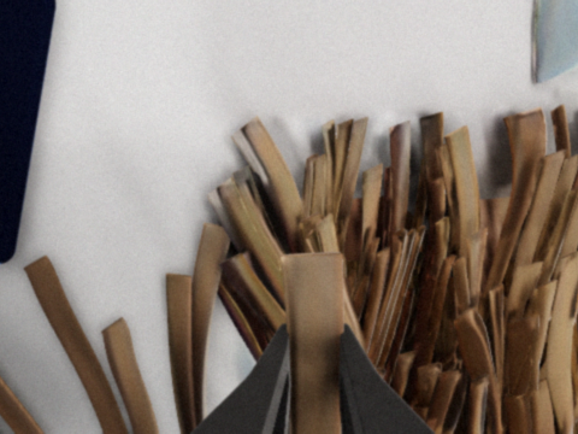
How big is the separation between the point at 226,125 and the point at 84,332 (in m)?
0.18

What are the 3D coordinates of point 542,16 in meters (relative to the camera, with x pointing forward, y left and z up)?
(0.257, -0.167, 0.132)

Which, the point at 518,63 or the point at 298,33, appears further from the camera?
the point at 518,63

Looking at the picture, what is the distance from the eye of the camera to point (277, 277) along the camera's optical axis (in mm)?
277

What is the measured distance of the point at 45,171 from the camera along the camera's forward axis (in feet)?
0.85

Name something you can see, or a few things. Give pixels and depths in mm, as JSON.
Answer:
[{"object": "dark blue phone", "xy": [4, 104], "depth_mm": 236}, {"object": "brown strip", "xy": [136, 397], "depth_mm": 322}]

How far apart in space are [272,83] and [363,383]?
0.20 meters

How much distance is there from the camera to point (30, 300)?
0.29 m

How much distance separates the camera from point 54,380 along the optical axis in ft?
1.02

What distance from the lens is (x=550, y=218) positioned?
10.67 inches

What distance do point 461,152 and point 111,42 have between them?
0.22m

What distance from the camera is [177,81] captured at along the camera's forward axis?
25.1 cm

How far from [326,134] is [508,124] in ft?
0.42

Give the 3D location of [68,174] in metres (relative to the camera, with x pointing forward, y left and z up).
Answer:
(0.263, 0.135, 0.026)

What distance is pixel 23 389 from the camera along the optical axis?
12.26 inches

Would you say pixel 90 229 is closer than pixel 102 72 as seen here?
No

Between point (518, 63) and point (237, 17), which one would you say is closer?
point (237, 17)

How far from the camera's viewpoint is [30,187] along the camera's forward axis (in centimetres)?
26.3
